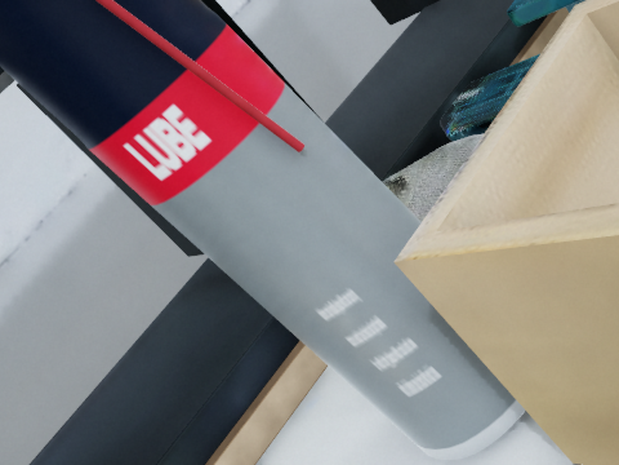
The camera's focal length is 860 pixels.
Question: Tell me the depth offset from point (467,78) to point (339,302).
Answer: -18.5 centimeters.

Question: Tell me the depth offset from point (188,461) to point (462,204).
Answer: -13.1 centimeters.

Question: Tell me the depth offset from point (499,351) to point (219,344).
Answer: 17.4 centimeters.

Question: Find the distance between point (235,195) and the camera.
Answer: 22.8 centimeters.

